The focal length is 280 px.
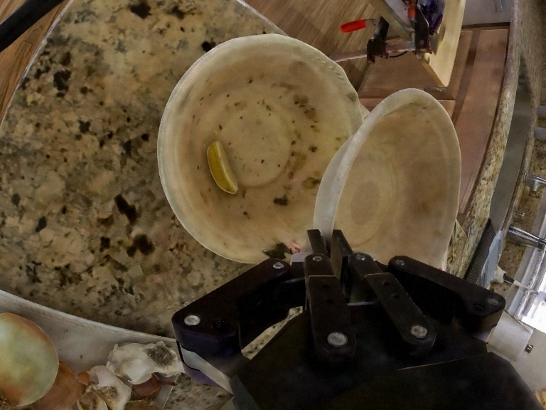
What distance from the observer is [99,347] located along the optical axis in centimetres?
24.6

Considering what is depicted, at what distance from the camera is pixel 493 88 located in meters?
0.712

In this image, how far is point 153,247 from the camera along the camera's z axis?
0.855 ft

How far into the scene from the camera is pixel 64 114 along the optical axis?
188 mm

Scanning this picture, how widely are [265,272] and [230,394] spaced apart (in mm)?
378

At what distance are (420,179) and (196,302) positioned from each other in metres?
0.265

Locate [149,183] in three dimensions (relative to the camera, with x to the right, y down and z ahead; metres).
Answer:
(-0.115, -0.020, 0.244)

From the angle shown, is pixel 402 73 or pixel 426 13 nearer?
pixel 426 13

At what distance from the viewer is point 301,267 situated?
128mm

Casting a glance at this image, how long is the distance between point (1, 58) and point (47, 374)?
123.3cm

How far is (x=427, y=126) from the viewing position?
0.724 ft

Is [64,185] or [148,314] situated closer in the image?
[64,185]

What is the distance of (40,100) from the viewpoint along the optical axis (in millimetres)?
172

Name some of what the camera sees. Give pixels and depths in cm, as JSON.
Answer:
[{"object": "garlic bulb", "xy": [106, 386], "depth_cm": 22.7}, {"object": "lemon wedge", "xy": [227, 184], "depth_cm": 26.5}]

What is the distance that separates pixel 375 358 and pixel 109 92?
0.262 metres

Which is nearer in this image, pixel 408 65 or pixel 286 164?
pixel 286 164

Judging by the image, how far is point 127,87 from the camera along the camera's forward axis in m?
0.210

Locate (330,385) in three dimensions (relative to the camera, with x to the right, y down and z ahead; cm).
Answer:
(1.5, 4.6, 6.0)
